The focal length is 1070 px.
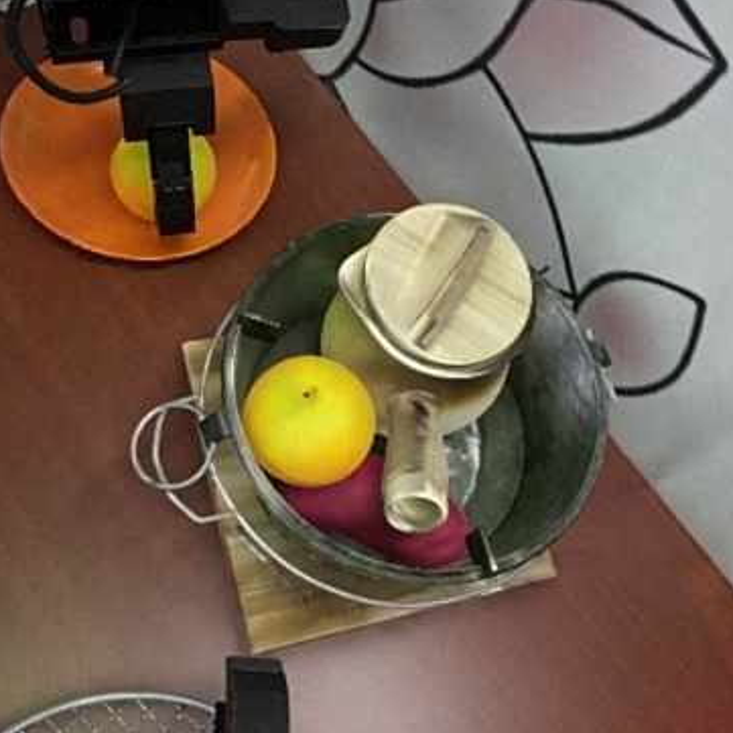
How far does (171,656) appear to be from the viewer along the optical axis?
681 mm

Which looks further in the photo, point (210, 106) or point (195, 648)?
point (195, 648)

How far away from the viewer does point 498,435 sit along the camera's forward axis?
70.4cm

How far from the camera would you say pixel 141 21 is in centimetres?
61.2

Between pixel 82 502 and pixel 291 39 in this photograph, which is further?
pixel 82 502

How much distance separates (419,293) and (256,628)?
23.8 centimetres

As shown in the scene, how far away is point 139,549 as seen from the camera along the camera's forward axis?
0.703 m

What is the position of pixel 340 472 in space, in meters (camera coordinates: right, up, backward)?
(-0.014, -0.057, -0.588)

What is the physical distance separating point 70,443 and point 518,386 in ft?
0.987

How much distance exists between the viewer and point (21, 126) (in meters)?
0.792

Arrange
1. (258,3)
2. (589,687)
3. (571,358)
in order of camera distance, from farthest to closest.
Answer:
(589,687) > (571,358) > (258,3)

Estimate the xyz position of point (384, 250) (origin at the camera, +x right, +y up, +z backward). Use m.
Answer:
(0.010, 0.065, -0.594)

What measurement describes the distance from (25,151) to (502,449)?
41.0 cm

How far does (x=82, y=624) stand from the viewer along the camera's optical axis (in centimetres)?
67.7

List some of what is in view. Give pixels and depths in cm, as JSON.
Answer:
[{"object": "round metal container", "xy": [543, 478], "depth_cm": 66.8}, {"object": "orange", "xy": [325, 403], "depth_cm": 58.0}]

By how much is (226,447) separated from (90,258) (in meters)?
0.181

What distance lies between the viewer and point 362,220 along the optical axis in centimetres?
65.4

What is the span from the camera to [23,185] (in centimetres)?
77.0
